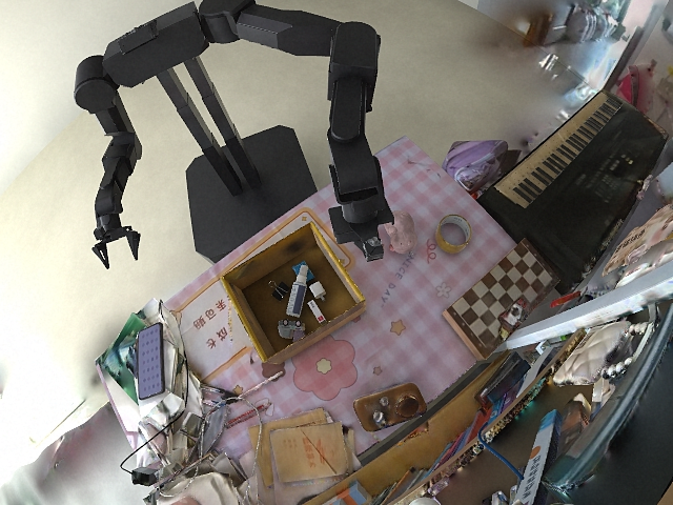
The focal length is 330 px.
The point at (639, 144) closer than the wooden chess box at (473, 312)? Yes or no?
no
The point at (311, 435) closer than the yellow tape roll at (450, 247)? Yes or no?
yes
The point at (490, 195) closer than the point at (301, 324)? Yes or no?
no
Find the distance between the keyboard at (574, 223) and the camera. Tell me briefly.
The camera is 27.5 inches from the keyboard at (574, 223).
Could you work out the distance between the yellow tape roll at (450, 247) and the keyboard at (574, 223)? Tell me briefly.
~14.2 inches
